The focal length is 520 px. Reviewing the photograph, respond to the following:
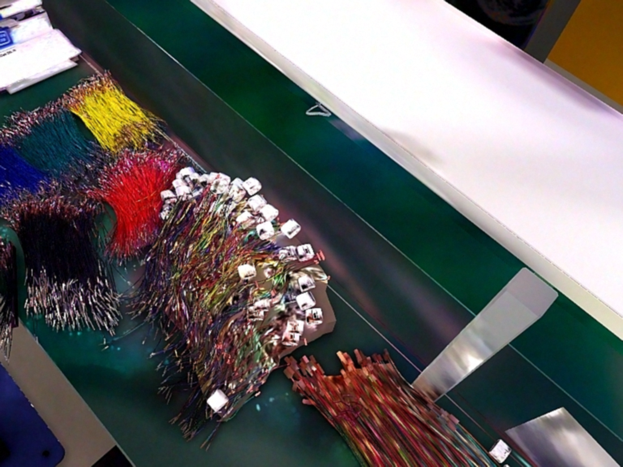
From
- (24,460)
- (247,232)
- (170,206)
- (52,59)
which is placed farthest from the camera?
(24,460)

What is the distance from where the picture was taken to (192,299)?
0.965 meters

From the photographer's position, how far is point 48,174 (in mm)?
1113

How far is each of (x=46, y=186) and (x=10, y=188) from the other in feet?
0.241

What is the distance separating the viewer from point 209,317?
0.954 metres

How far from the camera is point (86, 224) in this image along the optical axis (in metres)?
1.043

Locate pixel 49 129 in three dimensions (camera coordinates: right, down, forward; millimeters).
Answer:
(-583, -232, 1164)

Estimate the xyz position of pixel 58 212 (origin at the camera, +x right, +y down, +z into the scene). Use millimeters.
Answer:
(-498, -42, 1030)

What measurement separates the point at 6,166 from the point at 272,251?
620 millimetres

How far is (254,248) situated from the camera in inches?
37.90

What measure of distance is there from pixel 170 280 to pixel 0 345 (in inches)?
12.27

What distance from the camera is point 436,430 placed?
0.892 m

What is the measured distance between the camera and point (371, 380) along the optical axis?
3.065 ft

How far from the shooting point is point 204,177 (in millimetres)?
1078

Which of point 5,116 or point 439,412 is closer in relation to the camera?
point 439,412

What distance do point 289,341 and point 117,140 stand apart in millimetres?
622

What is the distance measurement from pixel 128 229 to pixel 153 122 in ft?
0.954

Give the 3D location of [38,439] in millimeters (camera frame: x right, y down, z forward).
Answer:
(-802, 607, 1539)

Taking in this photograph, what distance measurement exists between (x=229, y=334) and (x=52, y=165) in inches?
21.84

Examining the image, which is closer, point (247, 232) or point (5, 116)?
point (247, 232)

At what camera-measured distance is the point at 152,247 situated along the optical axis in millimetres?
994

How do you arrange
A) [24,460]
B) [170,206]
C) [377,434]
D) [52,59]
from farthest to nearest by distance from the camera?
[24,460] → [52,59] → [170,206] → [377,434]
